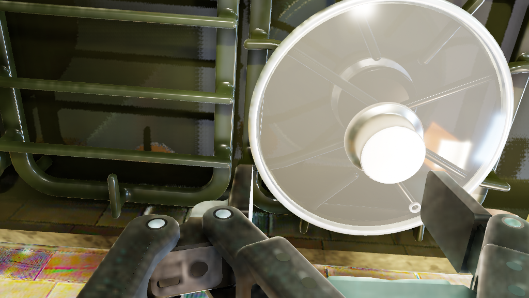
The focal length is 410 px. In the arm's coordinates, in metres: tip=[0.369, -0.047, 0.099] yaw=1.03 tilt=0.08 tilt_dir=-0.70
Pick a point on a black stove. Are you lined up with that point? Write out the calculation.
Black stove: pixel (134, 193)
Where the gripper would land: (311, 88)
Error right in the image ≈ -0.150 m
Error up in the image ≈ -0.121 m
Image right, in the arm's axes = (cos(yaw), sin(yaw)) = (cos(1.03), sin(1.03)) = (0.515, 0.857)
Image up, in the arm's axes = (-sin(yaw), cos(yaw)) = (-0.857, 0.515)
Move = error right × image right + error up × image up = -0.150 × (0.515, 0.857) + (-0.121) × (-0.857, 0.515) = (0.026, -0.191) m
Target = tip + move = (0.369, -0.047) + (0.026, -0.191) = (0.395, -0.238) m
Length of the move = √(0.026² + (-0.191)²) = 0.193 m
Lined up (within 0.02 m)? 0.193 ≥ 0.02, so no
